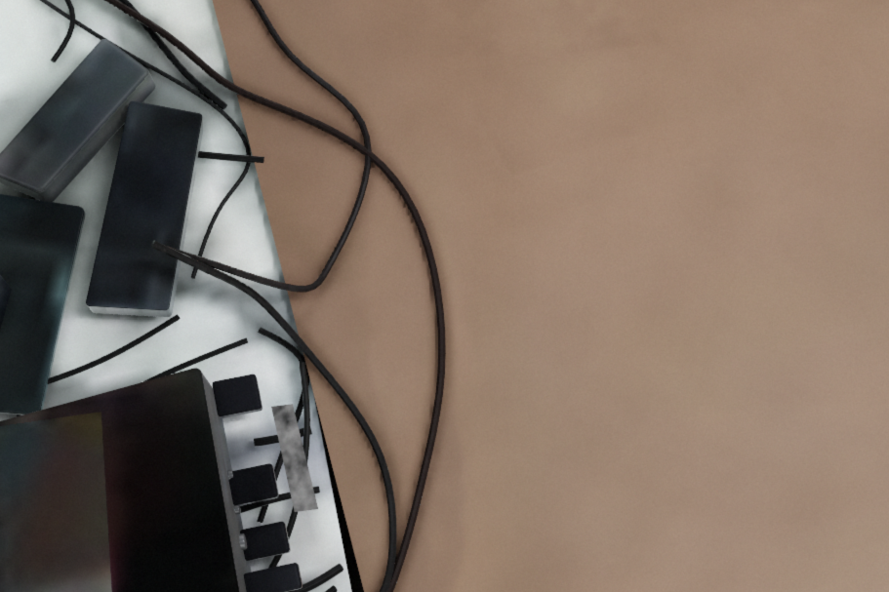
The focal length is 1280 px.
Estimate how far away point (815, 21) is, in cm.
103.7
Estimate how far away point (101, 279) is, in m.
0.903
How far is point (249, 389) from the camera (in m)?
0.884
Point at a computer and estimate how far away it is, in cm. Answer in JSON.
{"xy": [109, 559], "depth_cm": 78.8}
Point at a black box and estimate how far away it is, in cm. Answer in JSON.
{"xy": [147, 272], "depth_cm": 90.7}
